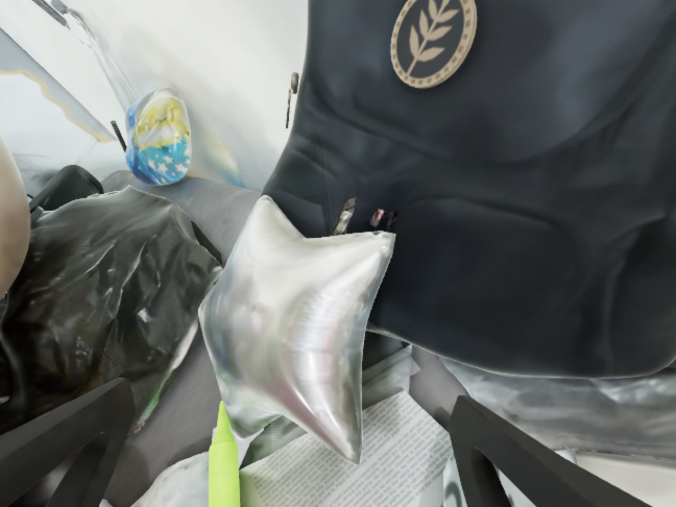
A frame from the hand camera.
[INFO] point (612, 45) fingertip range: 0.203 m
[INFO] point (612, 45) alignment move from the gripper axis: right: 0.139 m / up: 0.106 m
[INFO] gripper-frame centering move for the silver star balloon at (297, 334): left: 0.005 m / down: 0.041 m
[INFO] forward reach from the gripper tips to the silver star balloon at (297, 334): 0.096 m
